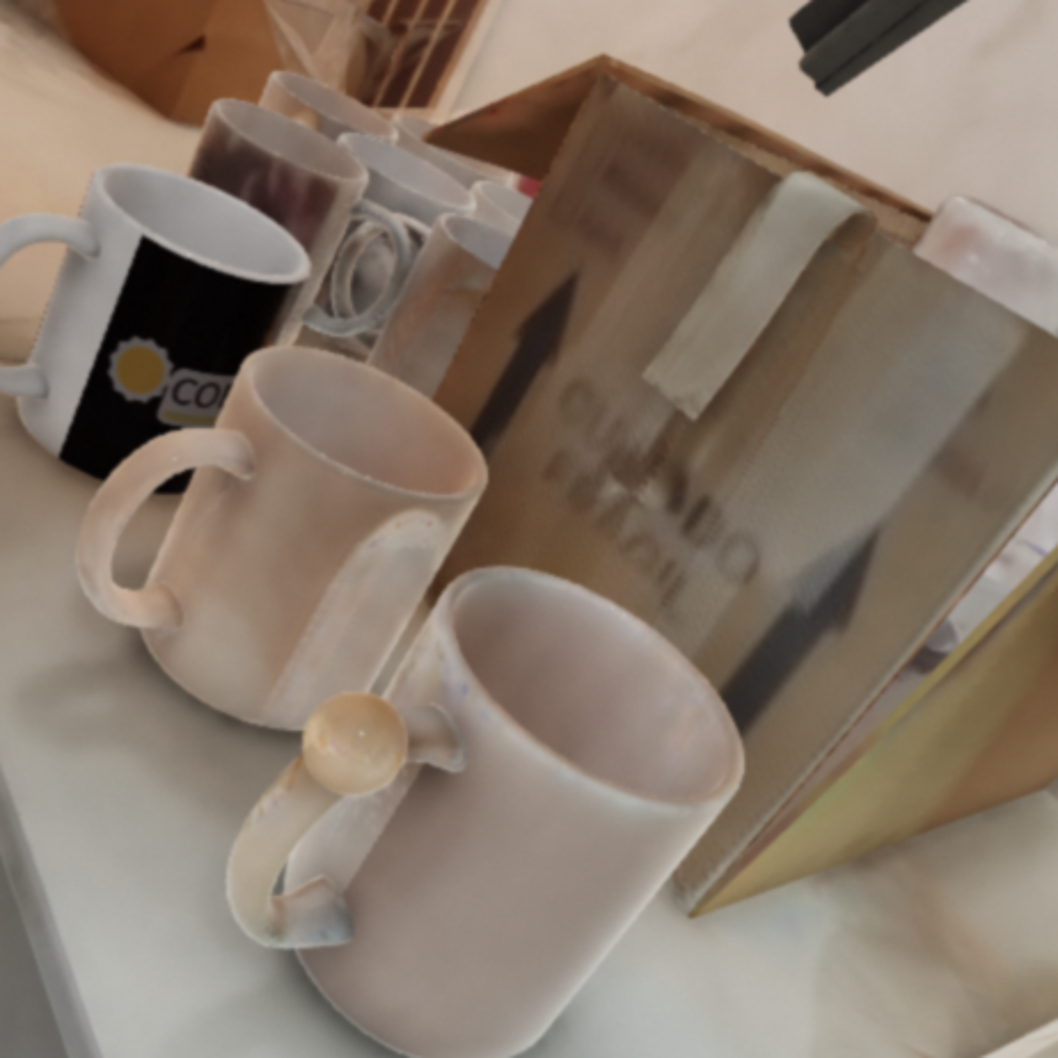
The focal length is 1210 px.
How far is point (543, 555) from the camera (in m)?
0.431
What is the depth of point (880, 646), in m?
0.344
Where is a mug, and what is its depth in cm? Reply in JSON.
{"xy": [516, 743], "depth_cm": 25.2}
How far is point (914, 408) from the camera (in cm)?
33.7
